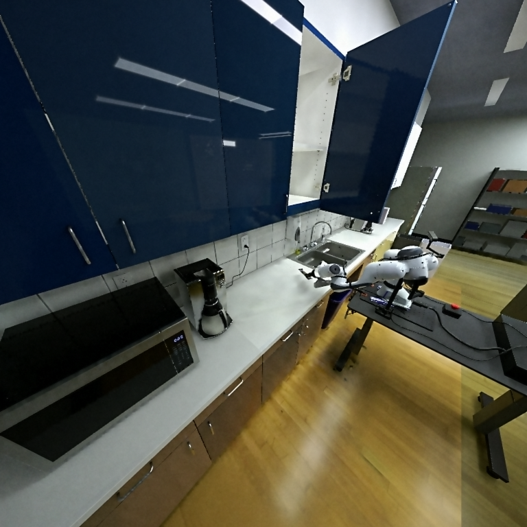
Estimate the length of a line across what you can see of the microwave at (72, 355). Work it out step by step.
Physical size ~ 49.8 cm
Edges: (43, 315), (118, 419)
Size in pixels = sqrt((118 - 43)**2 + (419 - 315)**2) = 128 px
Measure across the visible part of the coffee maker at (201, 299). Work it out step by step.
Physical size ~ 27.0 cm
Edges: (183, 305), (226, 293)
Size in pixels = sqrt((226 - 183)**2 + (305 - 293)**2) = 45 px
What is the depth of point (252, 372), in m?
1.009
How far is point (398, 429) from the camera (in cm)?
131.0
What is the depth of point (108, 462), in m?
0.576
